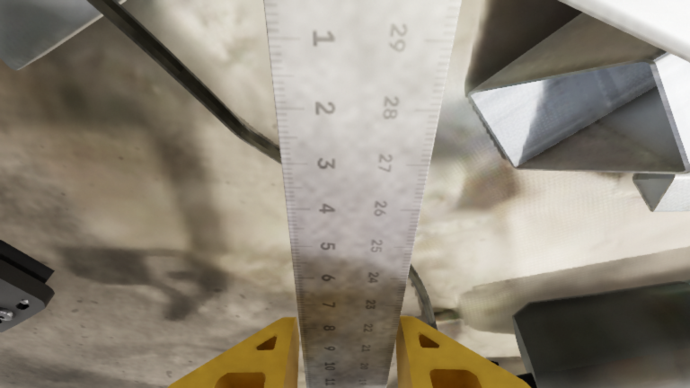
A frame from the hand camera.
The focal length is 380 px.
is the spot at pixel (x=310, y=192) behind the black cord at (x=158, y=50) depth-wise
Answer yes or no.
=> no
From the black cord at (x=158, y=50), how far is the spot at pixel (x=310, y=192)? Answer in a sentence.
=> The actual distance between the black cord at (x=158, y=50) and the spot at pixel (x=310, y=192) is close to 0.102 m.
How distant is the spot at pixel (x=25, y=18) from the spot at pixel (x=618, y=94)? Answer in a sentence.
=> In the real scene, the spot at pixel (x=618, y=94) and the spot at pixel (x=25, y=18) are separated by 0.236 m, point to point.
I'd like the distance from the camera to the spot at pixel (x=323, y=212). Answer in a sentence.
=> The estimated depth of the spot at pixel (x=323, y=212) from the camera is 0.069 m.
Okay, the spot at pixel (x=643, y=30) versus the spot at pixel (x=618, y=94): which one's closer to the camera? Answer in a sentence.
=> The spot at pixel (x=643, y=30) and the spot at pixel (x=618, y=94) differ in depth, and the closer of them is the spot at pixel (x=643, y=30).
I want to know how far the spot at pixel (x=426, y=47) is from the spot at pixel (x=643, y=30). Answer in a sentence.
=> The spot at pixel (x=643, y=30) lies at a distance from the spot at pixel (x=426, y=47) of about 0.042 m.
